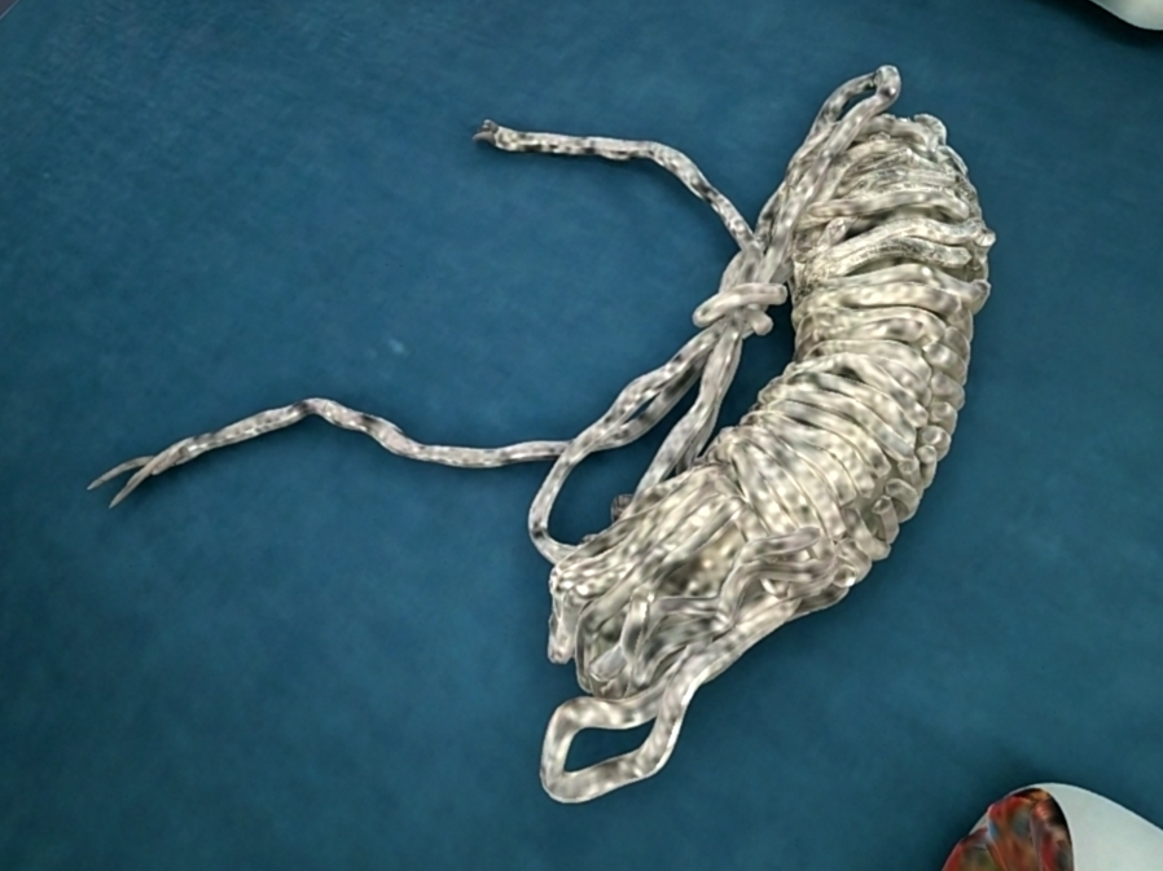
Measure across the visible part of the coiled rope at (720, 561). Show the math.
Actual size ≈ 15.1 cm
Edges: (556, 799), (976, 191)
Apparent size = √((976 - 556)² + (799 - 191)²) = 739 px
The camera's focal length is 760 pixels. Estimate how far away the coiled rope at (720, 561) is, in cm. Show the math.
Distance from the camera = focal length · actual size / apparent size = 760 · 15.1 / 739 = 15.5 cm
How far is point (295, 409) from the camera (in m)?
0.209
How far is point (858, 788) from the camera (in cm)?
16.5
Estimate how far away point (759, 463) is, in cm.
14.9
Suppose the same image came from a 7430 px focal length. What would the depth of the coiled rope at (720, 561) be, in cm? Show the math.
Distance from the camera = focal length · actual size / apparent size = 7430 · 15.1 / 739 = 151.8 cm
